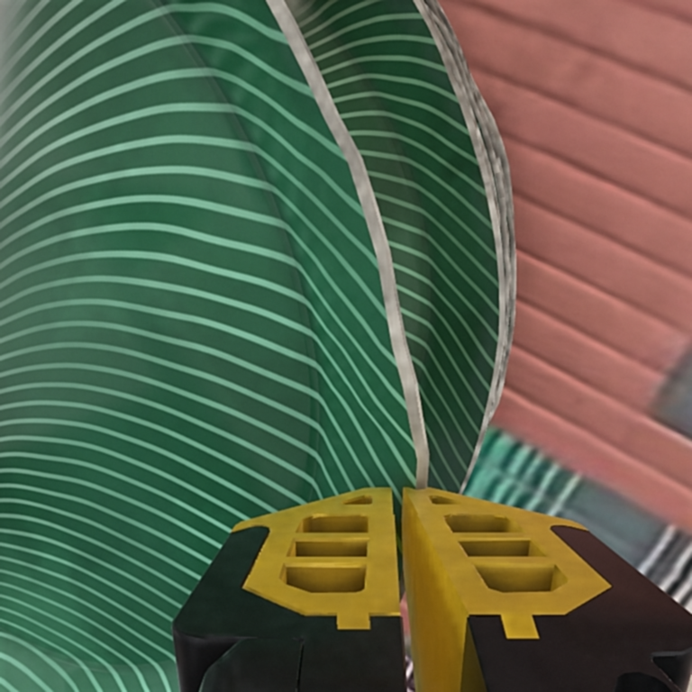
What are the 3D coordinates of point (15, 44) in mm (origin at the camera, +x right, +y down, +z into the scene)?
(-78, -71, 172)

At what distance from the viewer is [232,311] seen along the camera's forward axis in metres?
0.174

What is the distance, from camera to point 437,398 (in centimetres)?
26.4

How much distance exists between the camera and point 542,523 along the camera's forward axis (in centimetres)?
11.7

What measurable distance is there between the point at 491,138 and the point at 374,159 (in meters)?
0.042

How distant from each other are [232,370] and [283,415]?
17 millimetres

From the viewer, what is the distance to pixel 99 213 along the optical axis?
0.591 feet

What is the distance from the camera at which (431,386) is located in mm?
267

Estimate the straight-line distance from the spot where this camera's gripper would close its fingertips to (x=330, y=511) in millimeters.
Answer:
26

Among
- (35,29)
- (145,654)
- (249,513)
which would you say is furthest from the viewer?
(145,654)

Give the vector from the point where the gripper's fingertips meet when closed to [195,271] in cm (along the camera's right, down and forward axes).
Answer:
(-4.6, -5.1, 2.8)

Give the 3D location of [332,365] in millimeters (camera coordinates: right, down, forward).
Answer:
(-3, 4, 159)

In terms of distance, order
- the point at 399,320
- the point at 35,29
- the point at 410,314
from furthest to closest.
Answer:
the point at 410,314 → the point at 35,29 → the point at 399,320

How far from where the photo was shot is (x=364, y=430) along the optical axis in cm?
15.4

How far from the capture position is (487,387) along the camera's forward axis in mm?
237

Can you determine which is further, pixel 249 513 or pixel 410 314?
pixel 410 314

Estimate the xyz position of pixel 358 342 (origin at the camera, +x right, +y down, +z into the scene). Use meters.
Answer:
(0.002, -0.001, 0.139)

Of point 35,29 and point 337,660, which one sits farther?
point 35,29

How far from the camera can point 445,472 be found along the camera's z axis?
260mm

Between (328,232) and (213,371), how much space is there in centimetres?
6.2

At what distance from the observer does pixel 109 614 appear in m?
0.241

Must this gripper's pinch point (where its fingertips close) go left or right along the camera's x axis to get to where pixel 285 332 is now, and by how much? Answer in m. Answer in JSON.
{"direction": "left", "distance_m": 0.024}

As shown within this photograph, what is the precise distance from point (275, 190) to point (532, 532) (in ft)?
0.285

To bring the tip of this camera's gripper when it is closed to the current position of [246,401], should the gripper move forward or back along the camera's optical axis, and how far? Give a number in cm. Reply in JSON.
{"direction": "forward", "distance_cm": 3.6}

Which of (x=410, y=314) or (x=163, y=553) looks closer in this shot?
(x=163, y=553)

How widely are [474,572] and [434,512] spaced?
28mm

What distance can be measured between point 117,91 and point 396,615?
13.4 centimetres
